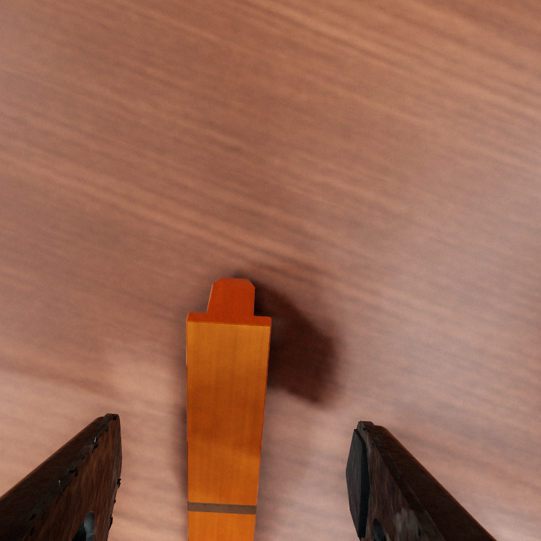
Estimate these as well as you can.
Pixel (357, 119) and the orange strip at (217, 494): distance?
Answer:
7.8 cm
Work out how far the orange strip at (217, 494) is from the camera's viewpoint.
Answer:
10.1 cm
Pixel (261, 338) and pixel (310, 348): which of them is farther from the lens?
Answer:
Pixel (310, 348)
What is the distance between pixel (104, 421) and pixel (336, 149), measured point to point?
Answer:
6.5 cm
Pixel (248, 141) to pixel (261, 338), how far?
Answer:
3.8 cm
